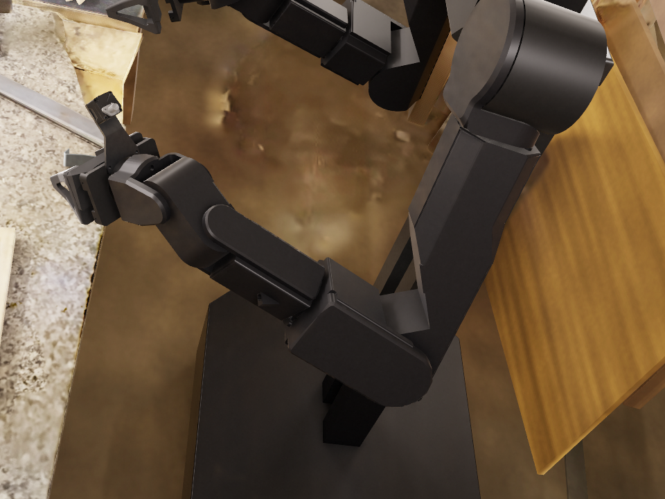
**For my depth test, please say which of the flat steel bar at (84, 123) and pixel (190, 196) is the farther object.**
the flat steel bar at (84, 123)

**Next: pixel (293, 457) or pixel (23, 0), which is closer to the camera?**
pixel (23, 0)

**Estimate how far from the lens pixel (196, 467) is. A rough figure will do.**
approximately 164 cm

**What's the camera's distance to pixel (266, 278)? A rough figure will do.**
approximately 89 cm

